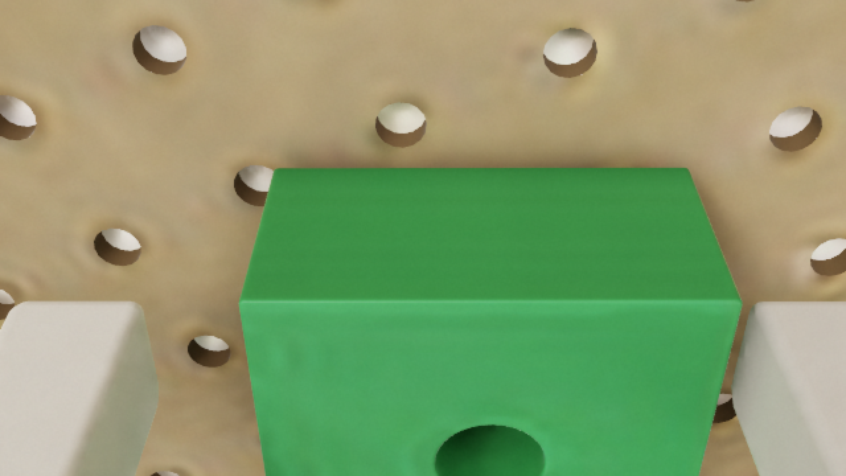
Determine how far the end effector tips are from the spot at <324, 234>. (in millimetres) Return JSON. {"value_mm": 23}
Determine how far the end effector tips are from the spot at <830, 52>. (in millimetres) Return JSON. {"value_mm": 67}
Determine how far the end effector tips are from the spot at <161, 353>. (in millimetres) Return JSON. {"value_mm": 63}
